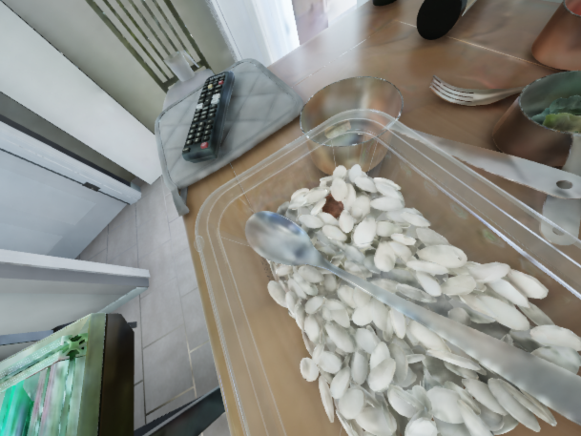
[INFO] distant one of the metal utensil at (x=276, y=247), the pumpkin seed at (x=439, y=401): The metal utensil
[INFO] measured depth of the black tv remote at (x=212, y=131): 22.1 cm
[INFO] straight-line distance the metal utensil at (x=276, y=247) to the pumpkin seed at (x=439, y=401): 11.2 cm
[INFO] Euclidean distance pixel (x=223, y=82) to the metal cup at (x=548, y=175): 33.0 cm
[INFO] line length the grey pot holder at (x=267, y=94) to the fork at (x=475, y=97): 23.3 cm
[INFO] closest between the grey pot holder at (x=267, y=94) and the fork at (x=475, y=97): The fork
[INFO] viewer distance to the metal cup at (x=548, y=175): 8.8 cm
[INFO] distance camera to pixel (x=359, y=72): 24.2 cm
